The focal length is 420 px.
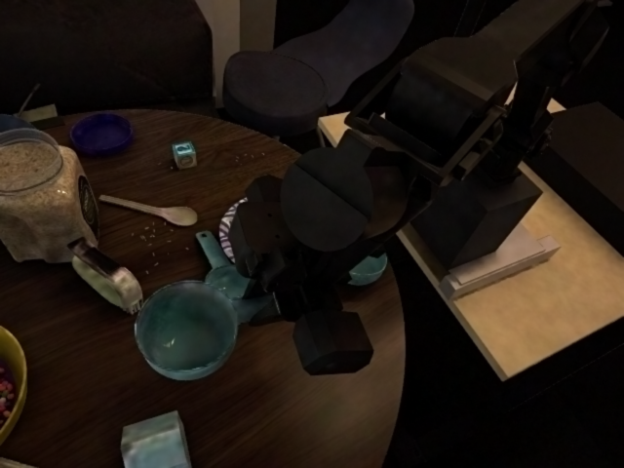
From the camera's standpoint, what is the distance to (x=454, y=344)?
5.829 ft

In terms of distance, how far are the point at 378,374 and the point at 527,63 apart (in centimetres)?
37.6

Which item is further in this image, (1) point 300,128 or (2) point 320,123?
(1) point 300,128

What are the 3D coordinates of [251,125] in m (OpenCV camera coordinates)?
(-0.272, -0.486, 1.892)

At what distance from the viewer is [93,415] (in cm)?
45.6

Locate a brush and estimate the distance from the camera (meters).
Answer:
(99, 268), 0.494 meters

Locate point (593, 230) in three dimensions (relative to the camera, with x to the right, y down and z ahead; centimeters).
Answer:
(72.5, -0.9, 109.1)

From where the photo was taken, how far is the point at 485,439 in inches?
61.23

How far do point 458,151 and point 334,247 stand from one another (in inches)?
3.87

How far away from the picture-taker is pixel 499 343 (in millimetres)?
856

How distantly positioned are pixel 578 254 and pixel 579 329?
21.6 cm

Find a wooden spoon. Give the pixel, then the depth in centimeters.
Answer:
(182,217), 63.4 centimeters

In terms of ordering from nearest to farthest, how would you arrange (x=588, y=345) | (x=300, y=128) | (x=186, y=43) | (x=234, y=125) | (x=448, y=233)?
(x=234, y=125) → (x=448, y=233) → (x=588, y=345) → (x=186, y=43) → (x=300, y=128)

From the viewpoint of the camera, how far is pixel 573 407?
1682mm

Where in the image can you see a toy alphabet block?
[182, 149]

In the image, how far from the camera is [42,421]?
1.465ft

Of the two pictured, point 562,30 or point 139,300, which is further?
point 139,300

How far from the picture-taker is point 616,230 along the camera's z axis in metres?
1.041

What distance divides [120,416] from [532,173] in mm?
1181

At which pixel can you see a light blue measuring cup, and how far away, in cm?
(201, 320), 43.7 cm

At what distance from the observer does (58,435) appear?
1.446 feet

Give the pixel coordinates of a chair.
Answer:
(263, 104)

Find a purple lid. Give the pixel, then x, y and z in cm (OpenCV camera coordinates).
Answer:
(95, 135), at (-36.7, -16.8, 71.6)
